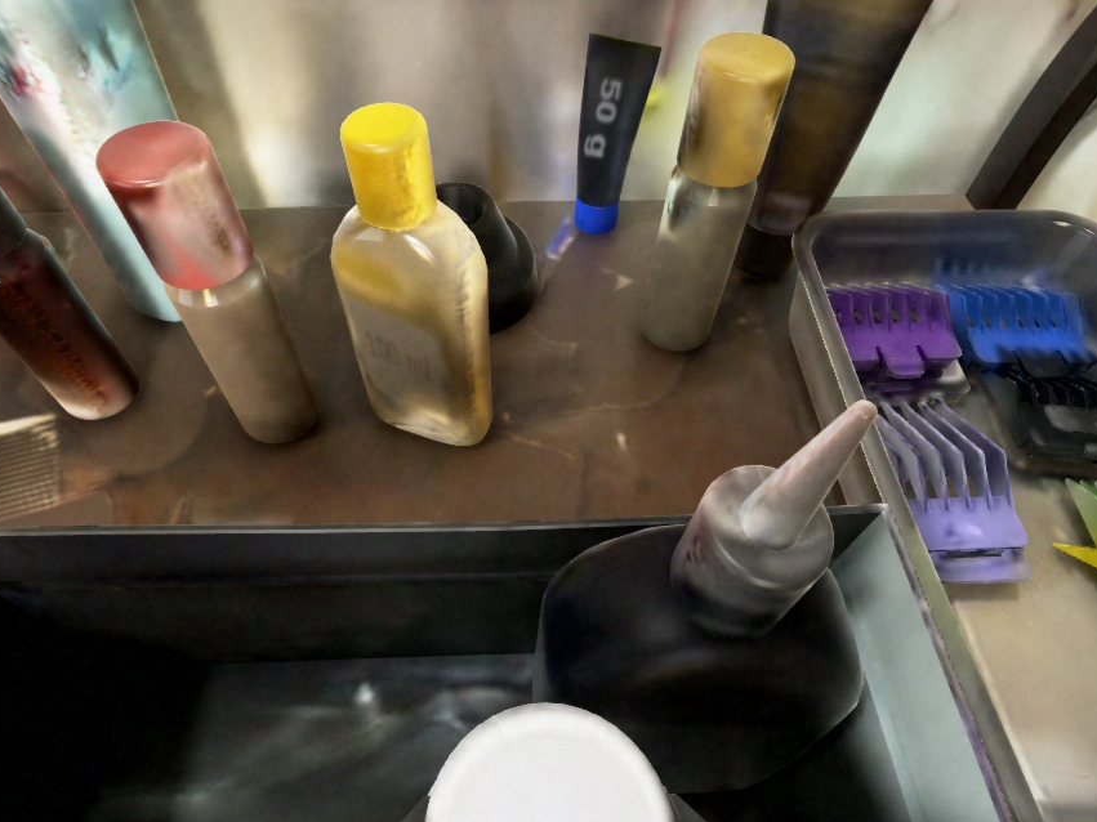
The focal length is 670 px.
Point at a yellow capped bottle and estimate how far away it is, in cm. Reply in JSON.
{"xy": [435, 384], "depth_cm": 24.5}
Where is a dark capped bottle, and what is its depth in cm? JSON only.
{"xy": [30, 320], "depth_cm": 23.9}
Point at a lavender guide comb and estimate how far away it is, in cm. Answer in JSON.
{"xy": [971, 523], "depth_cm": 22.7}
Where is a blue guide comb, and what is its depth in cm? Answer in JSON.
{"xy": [1046, 307], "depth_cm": 28.7}
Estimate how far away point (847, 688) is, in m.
0.133
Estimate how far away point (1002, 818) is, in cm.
12.0
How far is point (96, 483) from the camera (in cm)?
26.9
